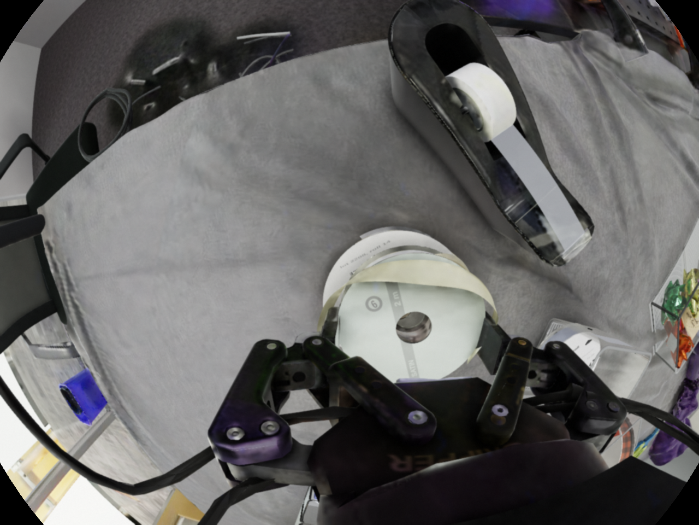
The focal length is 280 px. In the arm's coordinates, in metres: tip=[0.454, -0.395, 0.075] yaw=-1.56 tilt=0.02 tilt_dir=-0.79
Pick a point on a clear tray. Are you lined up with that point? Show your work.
Clear tray: pixel (656, 306)
Where the gripper would land: (400, 297)
Gap right in the picture ≈ 0.329 m
Gap up in the picture ≈ -0.009 m
Picture right, in the arm's axes = (cos(yaw), sin(yaw)) = (cos(-1.56), sin(-1.56)) = (0.011, -1.000)
Picture up, in the arm's axes = (-sin(yaw), cos(yaw)) = (1.000, 0.011)
Move = gap right × picture right + gap up × picture up = 0.329 × (0.011, -1.000) + (-0.009) × (1.000, 0.011) = (-0.005, -0.329) m
New position = tip + move = (0.454, -0.395) + (-0.005, -0.329) = (0.449, -0.724) m
Distance to move = √((-0.005)² + (-0.329)²) = 0.329 m
Lined up (within 0.02 m)? 0.329 ≥ 0.02, so no
